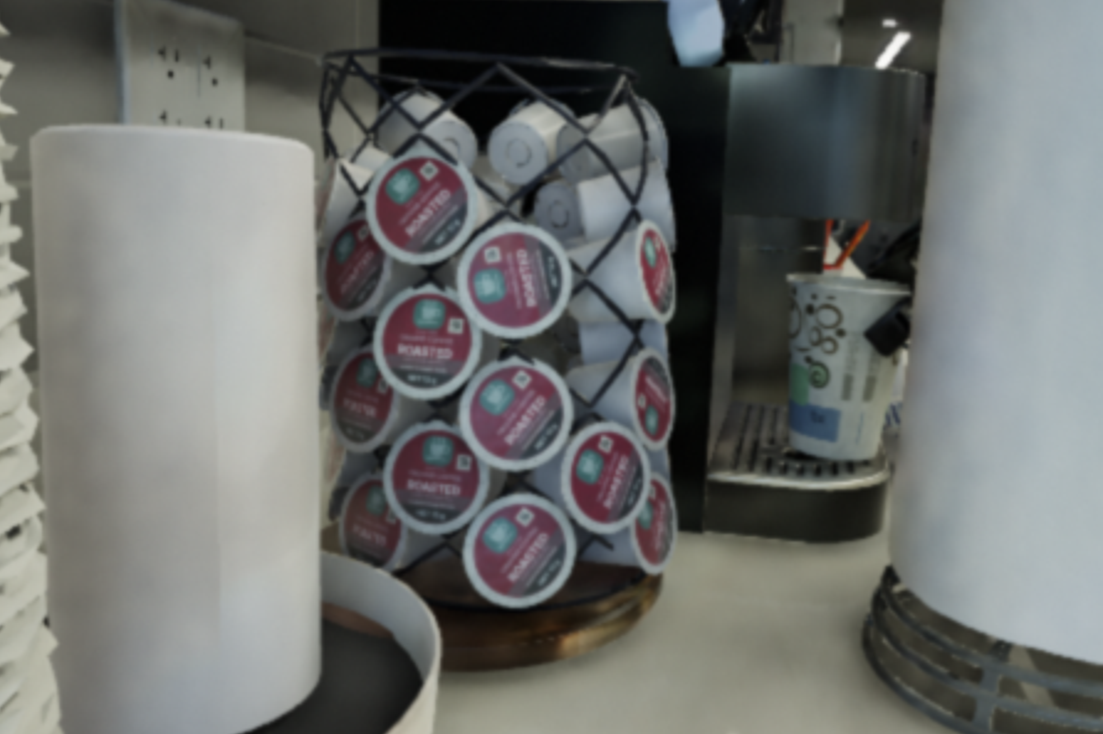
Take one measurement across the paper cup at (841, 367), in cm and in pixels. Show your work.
Actual size ≈ 7.0 cm
Endpoints: (789, 367), (897, 367)
Size in pixels = 897 - 789 = 108 px
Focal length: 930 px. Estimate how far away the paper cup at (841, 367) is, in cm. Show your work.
Depth = focal length · actual size / size in pixels = 930 · 7.0 / 108 = 60.3 cm
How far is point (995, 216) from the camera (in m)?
0.378
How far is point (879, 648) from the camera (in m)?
0.461
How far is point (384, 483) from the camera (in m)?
0.424
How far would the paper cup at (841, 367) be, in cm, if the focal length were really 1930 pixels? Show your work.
Depth = focal length · actual size / size in pixels = 1930 · 7.0 / 108 = 125.1 cm
